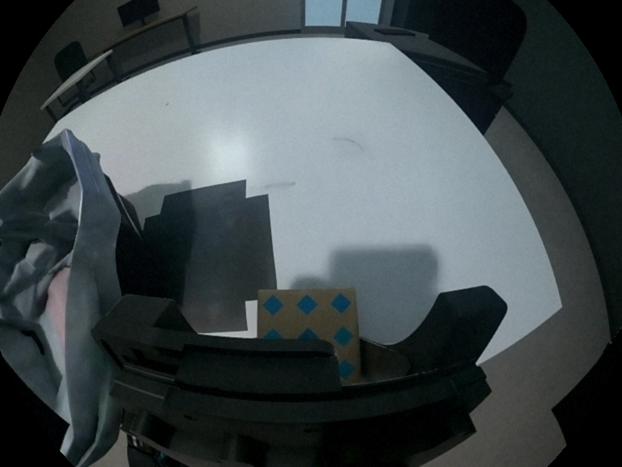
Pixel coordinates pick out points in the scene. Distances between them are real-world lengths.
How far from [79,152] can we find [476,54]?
1.386 meters

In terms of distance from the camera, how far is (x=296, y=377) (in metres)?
0.033

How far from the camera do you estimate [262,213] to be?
0.219m

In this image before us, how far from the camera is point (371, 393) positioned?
35 mm

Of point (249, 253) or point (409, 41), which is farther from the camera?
point (409, 41)

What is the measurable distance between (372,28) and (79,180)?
1.256m

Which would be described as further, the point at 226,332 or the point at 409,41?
the point at 409,41

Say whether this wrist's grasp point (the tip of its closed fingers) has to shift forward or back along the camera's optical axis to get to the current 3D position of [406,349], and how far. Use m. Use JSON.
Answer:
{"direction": "back", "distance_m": 0.082}

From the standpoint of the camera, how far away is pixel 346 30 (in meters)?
0.871

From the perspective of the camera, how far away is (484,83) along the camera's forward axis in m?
0.711

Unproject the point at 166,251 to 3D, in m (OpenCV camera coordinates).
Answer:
(-0.146, 0.018, 0.199)

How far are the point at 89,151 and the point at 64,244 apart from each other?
0.175 meters

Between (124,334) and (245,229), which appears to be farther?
(245,229)

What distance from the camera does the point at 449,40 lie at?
0.719 metres

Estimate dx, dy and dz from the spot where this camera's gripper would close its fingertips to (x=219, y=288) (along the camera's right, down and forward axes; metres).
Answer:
(-0.077, -0.027, 0.036)

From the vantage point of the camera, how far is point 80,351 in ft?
0.246

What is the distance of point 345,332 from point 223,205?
0.568 feet

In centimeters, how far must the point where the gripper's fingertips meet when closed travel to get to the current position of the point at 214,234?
13.1

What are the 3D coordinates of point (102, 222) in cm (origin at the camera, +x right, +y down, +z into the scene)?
(-14.3, -0.7, 11.1)

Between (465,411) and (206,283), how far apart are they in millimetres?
201

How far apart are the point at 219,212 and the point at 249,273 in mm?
74

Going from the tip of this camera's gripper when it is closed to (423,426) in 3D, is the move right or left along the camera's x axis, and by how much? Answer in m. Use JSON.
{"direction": "right", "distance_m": 0.025}

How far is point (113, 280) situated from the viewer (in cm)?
11.6

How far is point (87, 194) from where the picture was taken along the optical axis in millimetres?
96

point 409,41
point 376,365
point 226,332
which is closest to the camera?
point 376,365

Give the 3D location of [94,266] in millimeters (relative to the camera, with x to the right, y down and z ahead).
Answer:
(-140, 21, 99)

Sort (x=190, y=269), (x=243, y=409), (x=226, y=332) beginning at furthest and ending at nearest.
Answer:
(x=190, y=269) → (x=226, y=332) → (x=243, y=409)
